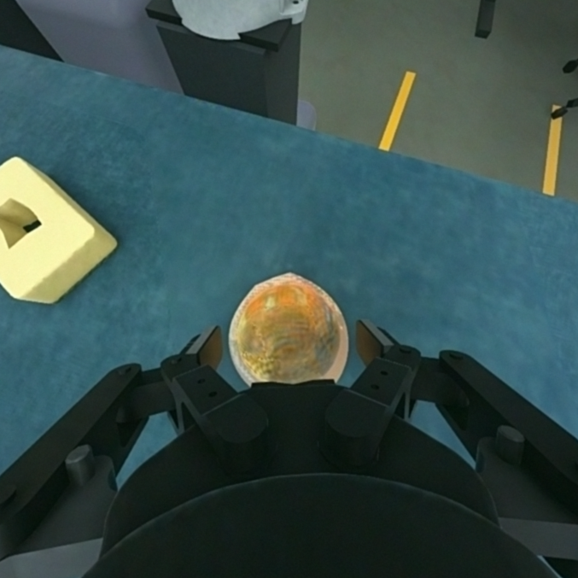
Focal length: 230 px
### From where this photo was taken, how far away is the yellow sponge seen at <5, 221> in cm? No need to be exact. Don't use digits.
Eighteen centimetres

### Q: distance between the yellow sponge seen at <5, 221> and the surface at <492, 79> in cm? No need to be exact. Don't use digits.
Two hundred three centimetres

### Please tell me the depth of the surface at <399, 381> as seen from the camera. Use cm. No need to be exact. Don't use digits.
Eight centimetres

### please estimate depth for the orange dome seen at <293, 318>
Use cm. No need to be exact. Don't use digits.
Thirteen centimetres

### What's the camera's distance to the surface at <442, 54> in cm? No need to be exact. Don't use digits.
One hundred twenty-five centimetres

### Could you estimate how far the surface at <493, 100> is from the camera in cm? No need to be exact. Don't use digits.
One hundred nineteen centimetres

